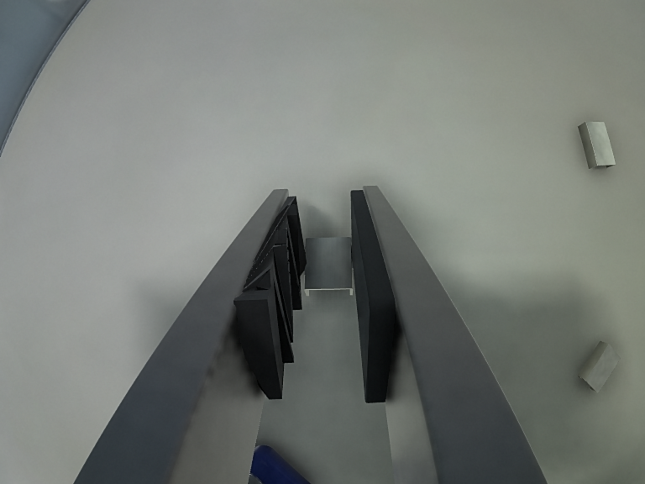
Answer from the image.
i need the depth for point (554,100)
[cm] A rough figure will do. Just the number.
10
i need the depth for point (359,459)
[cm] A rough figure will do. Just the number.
10
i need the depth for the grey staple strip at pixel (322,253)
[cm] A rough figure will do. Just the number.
8
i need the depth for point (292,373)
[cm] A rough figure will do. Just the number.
11
